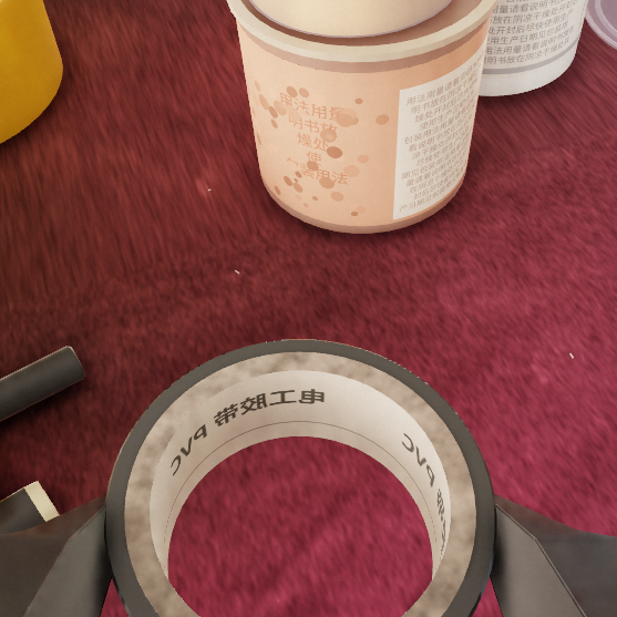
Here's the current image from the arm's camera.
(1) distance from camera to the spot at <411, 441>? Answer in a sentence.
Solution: It's 5.5 inches away.
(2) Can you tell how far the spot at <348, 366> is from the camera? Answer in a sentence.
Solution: That's 5.5 inches.
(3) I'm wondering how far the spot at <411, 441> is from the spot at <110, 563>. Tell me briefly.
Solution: Approximately 2.0 inches.
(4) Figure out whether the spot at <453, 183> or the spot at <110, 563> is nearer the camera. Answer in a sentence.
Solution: It looks like the spot at <110, 563> is nearer.
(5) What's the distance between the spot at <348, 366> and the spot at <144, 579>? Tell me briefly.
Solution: Roughly 1.8 inches.
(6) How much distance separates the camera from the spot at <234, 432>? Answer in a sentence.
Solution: The depth is 5.9 inches.
